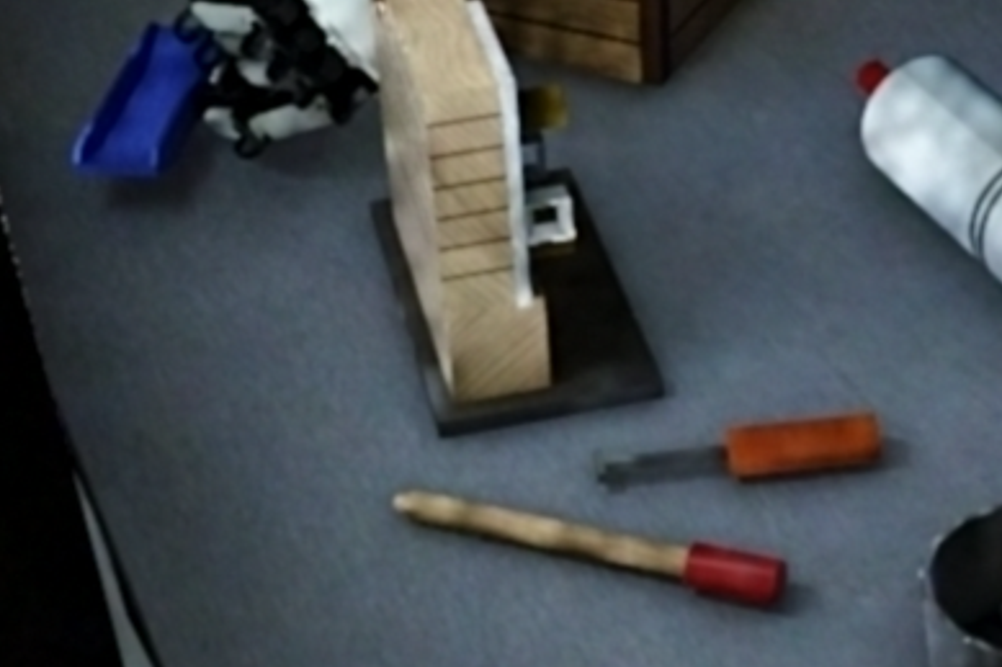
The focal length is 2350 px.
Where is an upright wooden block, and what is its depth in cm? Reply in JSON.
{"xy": [470, 222], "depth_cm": 103.7}
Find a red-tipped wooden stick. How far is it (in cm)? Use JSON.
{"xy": [578, 539], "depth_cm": 101.2}
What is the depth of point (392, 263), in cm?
118.6
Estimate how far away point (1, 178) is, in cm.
128.2
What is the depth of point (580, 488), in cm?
105.9
